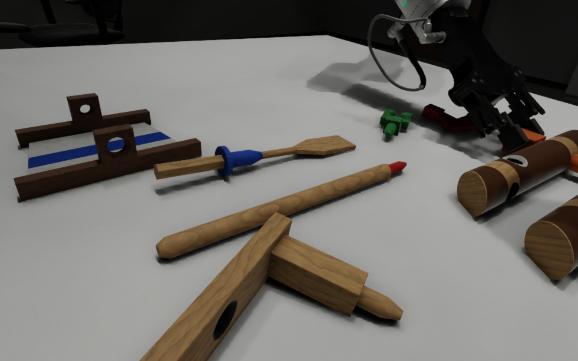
Query: Depth estimate for the wedge at x=438, y=112, please.
Result: 15.8 inches
Query: How far is the sail at x=93, y=139 from the wedge at x=438, y=112?
Result: 13.4 inches
Query: The oar at x=329, y=143 or the wooden bracket at x=317, y=274: which one is nearer the camera?
Result: the wooden bracket
Query: Along the viewing direction, how far away is the log at x=474, y=194?
Result: 9.8 inches
Query: Depth reading at the sail at x=93, y=139?
Result: 12.3 inches
Query: Am I right that the green forked peg at x=403, y=121 is closer to the camera than the mast at x=316, y=194, or not? True or false?
Result: false
Query: What depth does the camera see the point at x=256, y=92 at?
Result: 18.3 inches
Query: Depth estimate for the point at x=340, y=140, please.
Result: 13.3 inches
